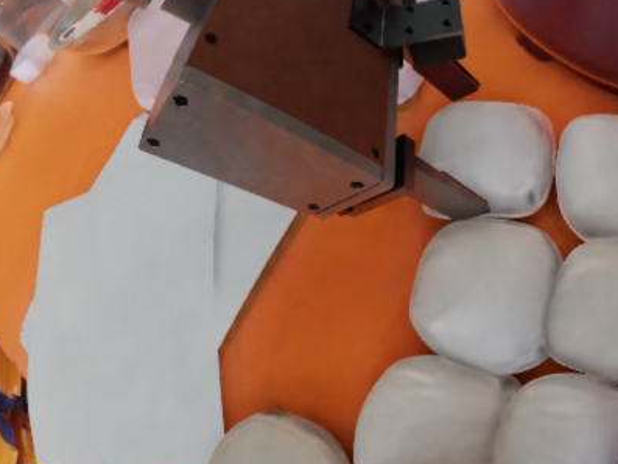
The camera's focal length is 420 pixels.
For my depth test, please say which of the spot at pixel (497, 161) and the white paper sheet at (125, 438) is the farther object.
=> white paper sheet at (125, 438)
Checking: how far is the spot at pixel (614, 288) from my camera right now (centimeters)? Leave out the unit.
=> 16.0
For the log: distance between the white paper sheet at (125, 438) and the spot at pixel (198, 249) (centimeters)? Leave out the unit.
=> 15.8
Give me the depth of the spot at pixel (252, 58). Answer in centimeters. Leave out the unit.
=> 12.2
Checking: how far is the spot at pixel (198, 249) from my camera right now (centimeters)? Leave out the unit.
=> 31.5
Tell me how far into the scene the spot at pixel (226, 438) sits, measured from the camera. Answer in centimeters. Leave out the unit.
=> 21.4
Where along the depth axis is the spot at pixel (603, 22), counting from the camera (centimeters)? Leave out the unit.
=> 19.2
